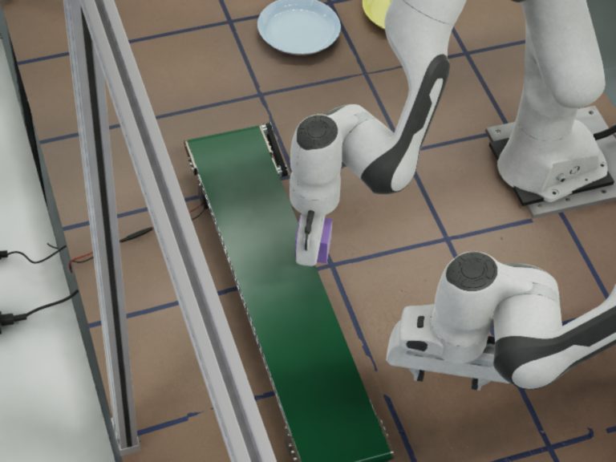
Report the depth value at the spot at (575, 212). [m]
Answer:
That's 2.66 m.
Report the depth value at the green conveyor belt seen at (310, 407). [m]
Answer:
That's 2.27 m.
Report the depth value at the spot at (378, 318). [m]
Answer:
That's 2.48 m.
